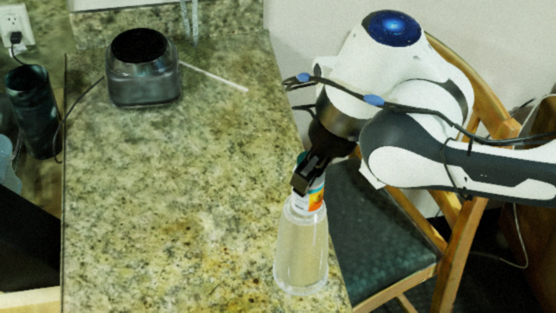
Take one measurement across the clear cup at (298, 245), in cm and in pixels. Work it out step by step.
Real size ≈ 9.0 cm
Endpoints: (276, 242), (328, 249)
Apparent size = √((328 − 276)² + (249 − 242)²) = 52 px
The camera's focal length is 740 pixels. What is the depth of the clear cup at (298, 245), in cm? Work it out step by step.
Distance = focal length × real size / apparent size = 740 × 9.0 / 52 = 128.1 cm
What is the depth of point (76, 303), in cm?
129.1
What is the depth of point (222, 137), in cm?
158.7
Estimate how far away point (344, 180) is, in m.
1.955
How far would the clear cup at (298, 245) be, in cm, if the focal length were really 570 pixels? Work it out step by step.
Distance = focal length × real size / apparent size = 570 × 9.0 / 52 = 98.7 cm
